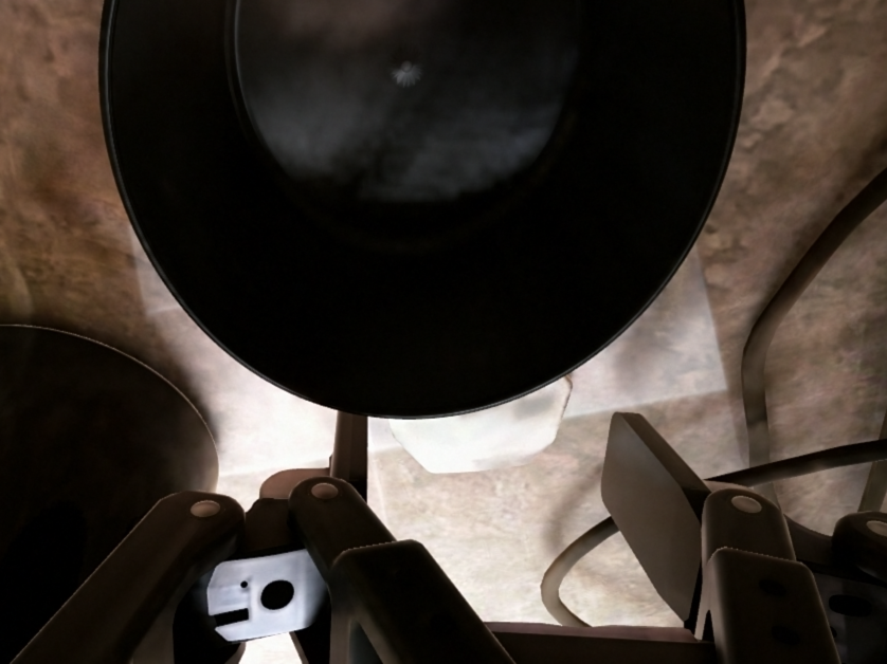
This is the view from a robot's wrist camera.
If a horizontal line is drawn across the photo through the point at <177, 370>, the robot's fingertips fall below it.
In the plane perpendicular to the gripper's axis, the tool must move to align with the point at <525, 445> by 1.3 cm right and 0.8 cm down.
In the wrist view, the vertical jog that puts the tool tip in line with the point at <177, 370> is 1.4 cm up.
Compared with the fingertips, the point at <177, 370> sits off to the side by 7.0 cm left.
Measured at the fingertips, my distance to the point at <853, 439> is 9.8 cm.
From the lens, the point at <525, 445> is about 18.5 cm away.
